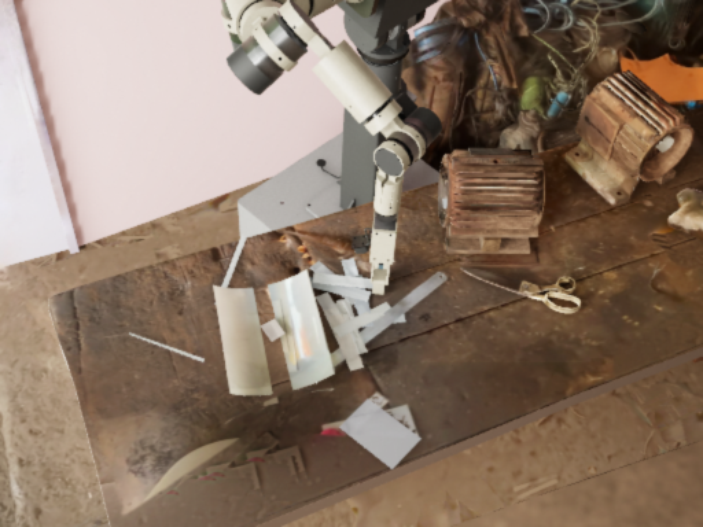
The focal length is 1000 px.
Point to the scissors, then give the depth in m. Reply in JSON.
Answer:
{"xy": [525, 287], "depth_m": 1.817}

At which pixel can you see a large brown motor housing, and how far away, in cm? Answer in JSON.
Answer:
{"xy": [611, 129], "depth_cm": 190.7}

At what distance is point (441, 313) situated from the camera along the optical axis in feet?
5.87

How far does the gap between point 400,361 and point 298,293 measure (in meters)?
0.22

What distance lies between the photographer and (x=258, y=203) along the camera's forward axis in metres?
2.73

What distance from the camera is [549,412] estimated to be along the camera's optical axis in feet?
5.57

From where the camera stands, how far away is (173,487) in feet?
5.10

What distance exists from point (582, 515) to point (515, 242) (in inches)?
37.12

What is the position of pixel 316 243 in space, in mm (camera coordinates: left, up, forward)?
(66, 37, 1883)

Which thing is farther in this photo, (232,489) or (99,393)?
(99,393)

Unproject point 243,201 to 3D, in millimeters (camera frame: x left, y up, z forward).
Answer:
(295, 171, 2738)

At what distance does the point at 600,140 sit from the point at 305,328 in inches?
27.48

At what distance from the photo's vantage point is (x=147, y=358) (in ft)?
5.59

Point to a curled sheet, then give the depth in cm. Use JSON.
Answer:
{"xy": [315, 365], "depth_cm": 169.4}

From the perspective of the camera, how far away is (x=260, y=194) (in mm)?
2757

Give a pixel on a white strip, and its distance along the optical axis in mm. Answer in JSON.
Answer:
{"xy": [317, 277], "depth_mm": 1818}

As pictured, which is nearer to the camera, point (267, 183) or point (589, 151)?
point (589, 151)

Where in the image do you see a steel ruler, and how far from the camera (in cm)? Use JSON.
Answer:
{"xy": [367, 332], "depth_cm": 175.3}

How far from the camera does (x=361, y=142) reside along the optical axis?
8.121 feet

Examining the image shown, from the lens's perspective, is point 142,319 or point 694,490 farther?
point 694,490

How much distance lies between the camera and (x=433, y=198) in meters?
1.97

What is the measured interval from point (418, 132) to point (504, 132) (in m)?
1.58
